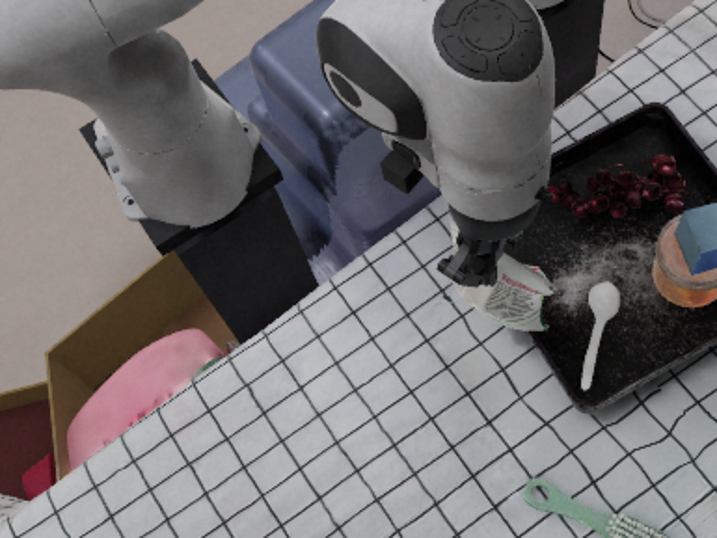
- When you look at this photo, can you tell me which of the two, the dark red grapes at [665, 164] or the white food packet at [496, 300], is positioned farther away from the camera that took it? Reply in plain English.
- The dark red grapes is the farther one.
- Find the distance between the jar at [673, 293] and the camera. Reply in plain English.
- That's 1.066 m.
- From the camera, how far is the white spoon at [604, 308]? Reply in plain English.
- Estimated at 1.087 m.
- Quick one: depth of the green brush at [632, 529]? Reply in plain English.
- 0.989 m or so.
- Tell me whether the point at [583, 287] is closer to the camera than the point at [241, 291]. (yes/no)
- yes
